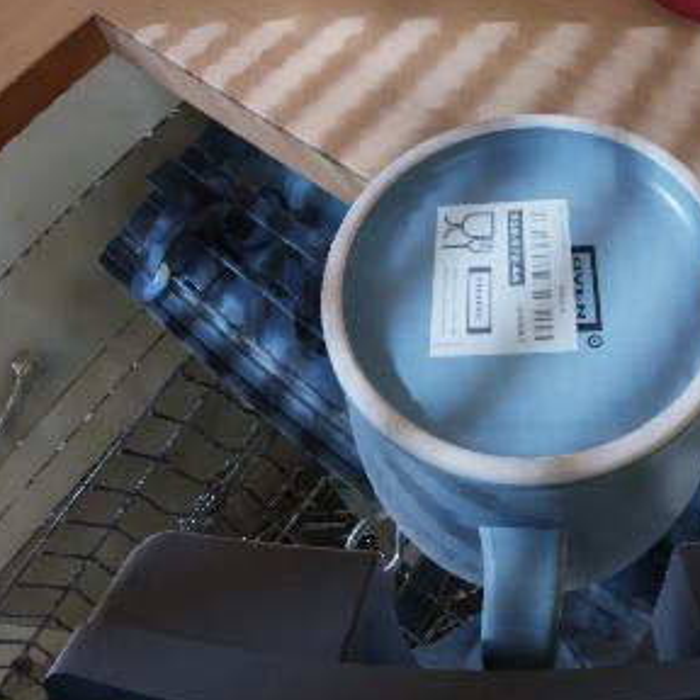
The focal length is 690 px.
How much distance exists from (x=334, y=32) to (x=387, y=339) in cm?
22.0

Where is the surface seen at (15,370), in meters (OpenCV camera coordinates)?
(-0.224, 0.024, 0.433)

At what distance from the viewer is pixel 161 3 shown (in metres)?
0.32

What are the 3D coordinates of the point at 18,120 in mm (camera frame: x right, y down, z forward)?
(-188, -115, 340)

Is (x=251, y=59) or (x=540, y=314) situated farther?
(x=251, y=59)

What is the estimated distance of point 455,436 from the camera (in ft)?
0.36

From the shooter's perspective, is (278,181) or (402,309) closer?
(402,309)

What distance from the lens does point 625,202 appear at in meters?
0.12

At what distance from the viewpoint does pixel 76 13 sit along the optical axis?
1.100ft

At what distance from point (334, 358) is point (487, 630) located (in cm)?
5.6

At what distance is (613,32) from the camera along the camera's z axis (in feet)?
0.86

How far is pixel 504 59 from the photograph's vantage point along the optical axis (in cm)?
26.5

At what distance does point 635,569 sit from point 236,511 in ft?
2.24

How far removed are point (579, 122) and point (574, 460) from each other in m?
0.07

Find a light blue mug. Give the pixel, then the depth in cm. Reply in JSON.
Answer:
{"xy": [501, 448], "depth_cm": 10.6}

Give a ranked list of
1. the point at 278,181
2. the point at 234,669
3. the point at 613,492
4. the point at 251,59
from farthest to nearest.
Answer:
the point at 278,181 → the point at 251,59 → the point at 613,492 → the point at 234,669

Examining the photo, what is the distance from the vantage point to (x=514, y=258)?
0.398ft

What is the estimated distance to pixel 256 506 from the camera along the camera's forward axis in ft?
2.99
